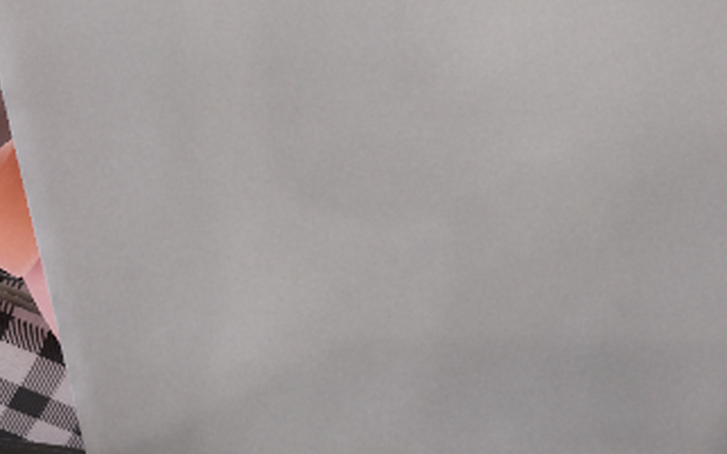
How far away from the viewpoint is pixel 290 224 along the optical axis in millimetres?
95

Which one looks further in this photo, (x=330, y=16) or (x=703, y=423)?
(x=703, y=423)

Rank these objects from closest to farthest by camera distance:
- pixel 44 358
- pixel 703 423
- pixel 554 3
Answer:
1. pixel 554 3
2. pixel 703 423
3. pixel 44 358

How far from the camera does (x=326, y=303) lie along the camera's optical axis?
9.9 centimetres

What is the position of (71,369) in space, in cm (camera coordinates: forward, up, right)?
(10.4, -1.1, -2.2)

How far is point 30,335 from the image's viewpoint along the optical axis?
0.30m

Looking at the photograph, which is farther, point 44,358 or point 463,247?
point 44,358

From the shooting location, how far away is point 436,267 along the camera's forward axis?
0.10 m

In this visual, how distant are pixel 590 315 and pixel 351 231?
0.02 metres

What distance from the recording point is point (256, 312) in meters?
0.10

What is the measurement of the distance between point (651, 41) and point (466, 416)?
0.116 feet

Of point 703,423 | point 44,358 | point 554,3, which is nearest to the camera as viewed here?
point 554,3

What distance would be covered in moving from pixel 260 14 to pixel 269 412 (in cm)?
3.5

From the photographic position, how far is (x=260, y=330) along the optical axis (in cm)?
10.1

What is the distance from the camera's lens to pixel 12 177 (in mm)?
263

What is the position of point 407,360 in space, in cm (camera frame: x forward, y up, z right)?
(10.3, -1.0, 0.3)

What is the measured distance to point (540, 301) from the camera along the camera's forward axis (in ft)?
0.32

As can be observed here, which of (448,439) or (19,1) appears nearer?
(19,1)

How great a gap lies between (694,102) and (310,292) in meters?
0.03

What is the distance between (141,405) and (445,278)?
0.03m

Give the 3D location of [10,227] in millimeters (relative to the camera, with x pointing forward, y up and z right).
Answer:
(264, 0, -67)

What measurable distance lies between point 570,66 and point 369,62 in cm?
1.3

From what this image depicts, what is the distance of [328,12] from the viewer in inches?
3.31
